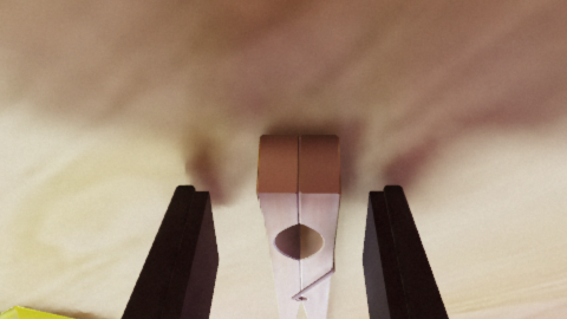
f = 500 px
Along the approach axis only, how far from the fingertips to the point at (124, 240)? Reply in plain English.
To be level with the point at (124, 240), the gripper must still advance 1.9 centimeters.
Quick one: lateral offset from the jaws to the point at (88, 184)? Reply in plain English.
Lining my fingers up with the point at (88, 184) takes a sideways move of 4.8 centimeters to the left.
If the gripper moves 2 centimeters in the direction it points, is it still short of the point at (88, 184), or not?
no
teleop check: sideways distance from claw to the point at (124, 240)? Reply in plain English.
The side offset from the fingertips to the point at (124, 240) works out to 4.8 centimeters to the left.
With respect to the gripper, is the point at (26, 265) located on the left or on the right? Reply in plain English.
With the gripper as reference, the point at (26, 265) sits to the left.
